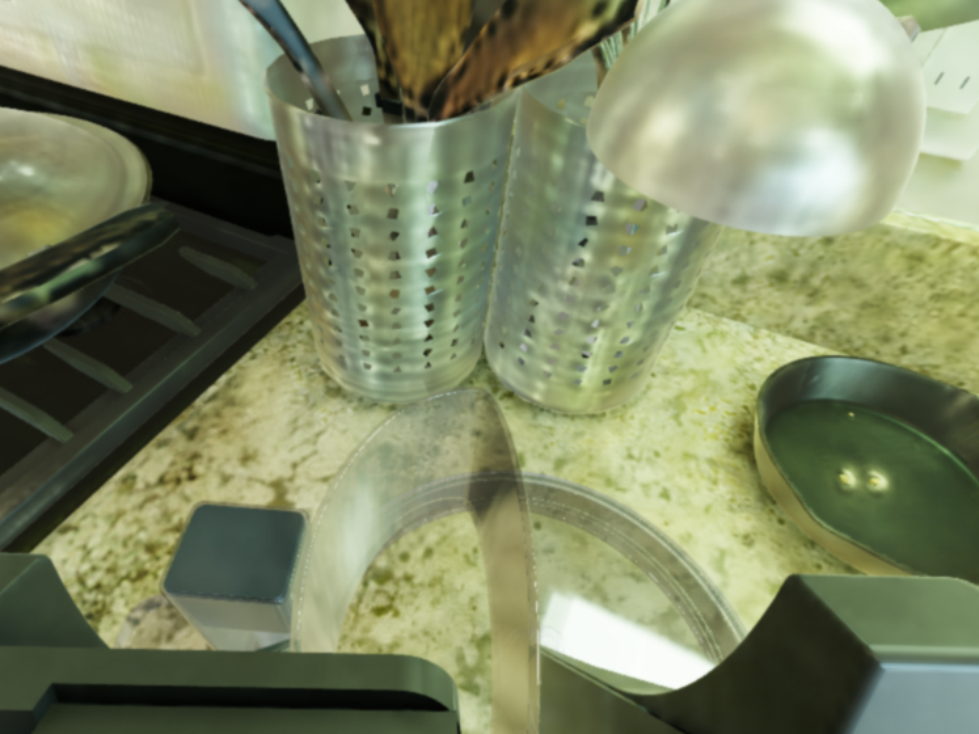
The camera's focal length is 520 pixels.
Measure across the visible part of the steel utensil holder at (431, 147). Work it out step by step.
Actual size: about 17.3 cm
Edge pixels: (346, 390), (389, 98)
Size in pixels = sqrt((389 - 346)^2 + (390 - 98)^2) = 295 px
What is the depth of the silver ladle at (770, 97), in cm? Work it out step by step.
Actual size: about 7.5 cm
Edge pixels: (620, 53), (922, 143)
Size in pixels = sqrt((922 - 620)^2 + (143 - 53)^2) = 315 px
Depth = focal length * actual size / size in pixels = 520 * 7.5 / 315 = 12.4 cm
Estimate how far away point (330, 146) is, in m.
0.220
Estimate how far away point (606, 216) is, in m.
0.238
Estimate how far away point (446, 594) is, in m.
0.266
